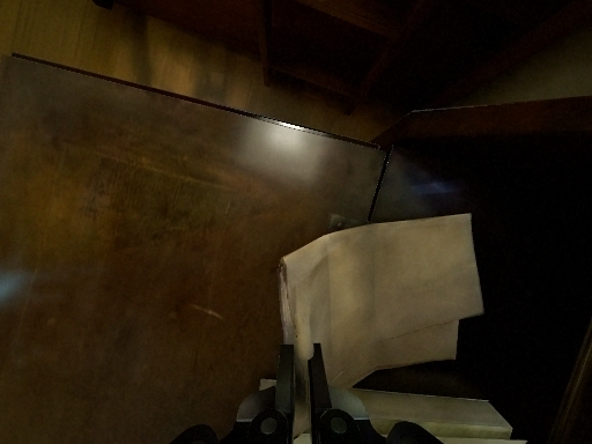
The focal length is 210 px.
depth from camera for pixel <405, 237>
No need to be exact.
16 centimeters.

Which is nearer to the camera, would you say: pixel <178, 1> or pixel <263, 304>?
Pixel <263, 304>.

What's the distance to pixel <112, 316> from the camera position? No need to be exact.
18 centimeters.

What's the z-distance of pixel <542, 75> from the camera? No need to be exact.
58 centimeters.

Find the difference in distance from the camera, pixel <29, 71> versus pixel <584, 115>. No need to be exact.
8 centimeters.

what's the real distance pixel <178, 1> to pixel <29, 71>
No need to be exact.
90 centimeters.

